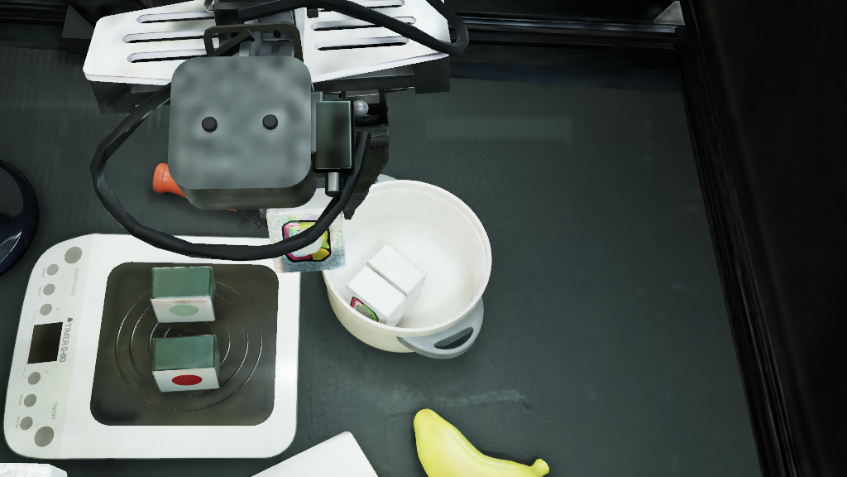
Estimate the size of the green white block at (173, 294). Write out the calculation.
Actual span ≈ 4.4 cm
Opposite edges: (150, 295), (215, 293)
Apparent span = √((215 - 150)² + (295 - 293)²) = 65 px
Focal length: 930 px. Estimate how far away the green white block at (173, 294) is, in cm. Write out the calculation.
Distance = focal length · actual span / apparent span = 930 · 4.4 / 65 = 63.0 cm
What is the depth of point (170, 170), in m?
0.305
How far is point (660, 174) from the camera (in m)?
0.758
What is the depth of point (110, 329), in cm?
60.7
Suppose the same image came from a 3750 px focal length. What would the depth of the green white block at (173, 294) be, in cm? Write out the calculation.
Distance = focal length · actual span / apparent span = 3750 · 4.4 / 65 = 253.8 cm
